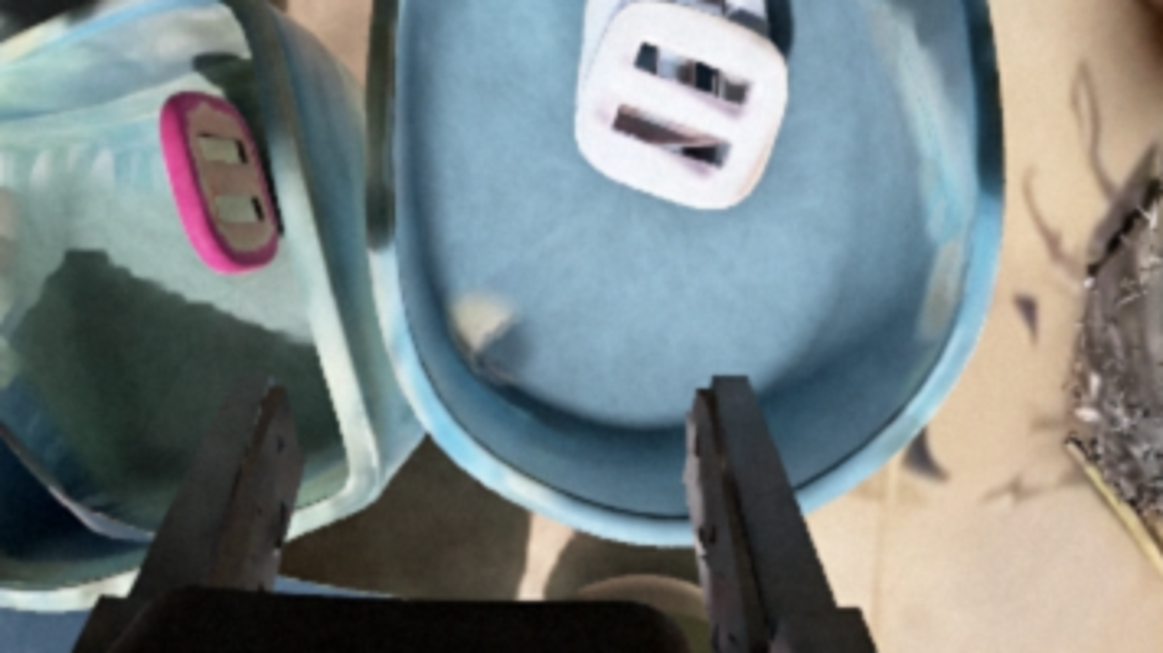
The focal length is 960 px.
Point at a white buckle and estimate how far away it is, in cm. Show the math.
Location: (772, 83)
Endpoints: (588, 71), (777, 134)
Apparent size = sqrt((777 - 588)**2 + (134 - 71)**2) = 199 px
Actual size ~ 4.0 cm
Distance from the camera = focal length * actual size / apparent size = 960 * 4.0 / 199 = 19.3 cm
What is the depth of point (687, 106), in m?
0.189
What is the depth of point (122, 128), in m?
0.215
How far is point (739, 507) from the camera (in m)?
0.095
